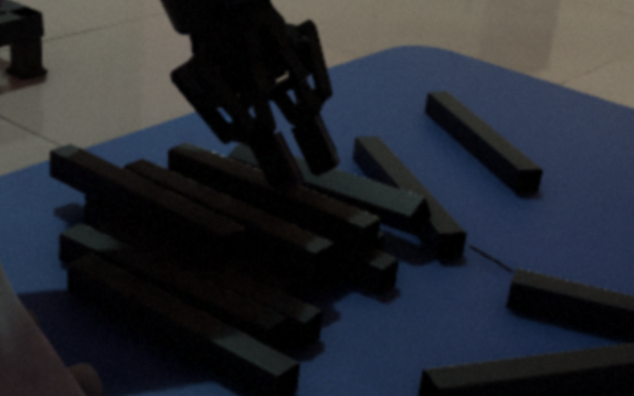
What is the depth value of the dark square tube at x=304, y=331, in centimeters? Leave out the unit. 72.2
The spot at pixel x=567, y=92 is how far from the camera, in centimeters? Leave out the unit. 117.1
Give me the direct distance from the spot at pixel x=565, y=28 to the dark square tube at x=304, y=331. Report lengths in centimeters. Leave out the unit. 78.0
